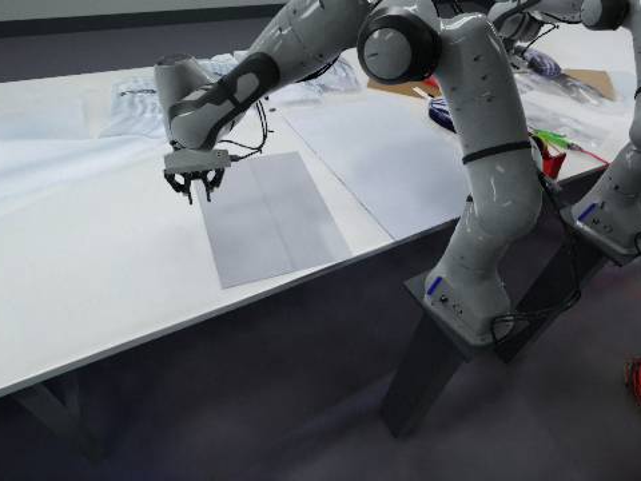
Question: I need to know which of the clear wrapper located at <593, 135> and the point at <98, 445> is farther from the camera. Reply in plain English.
Answer: The clear wrapper located at <593, 135> is the more distant one.

Question: Depth estimate for the crumpled clear bag located at <576, 91>, please. Measure in feet. Reply in plain English.
Answer: 5.8 feet or so.

Question: Which of the point at <301, 46> or the point at <632, 193> is the shorter distance from the camera? Reply in plain English.
Answer: The point at <301, 46>, it seems.

